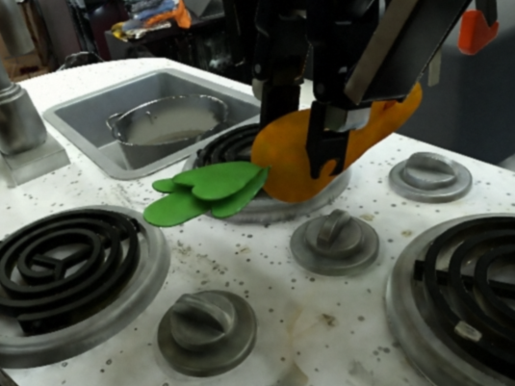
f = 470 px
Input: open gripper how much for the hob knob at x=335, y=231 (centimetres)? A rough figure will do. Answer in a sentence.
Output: I'd put it at 4 centimeters.
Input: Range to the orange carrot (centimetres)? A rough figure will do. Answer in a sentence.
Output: I'd say 22 centimeters.
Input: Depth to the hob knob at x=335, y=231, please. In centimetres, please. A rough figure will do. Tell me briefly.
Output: Roughly 28 centimeters.
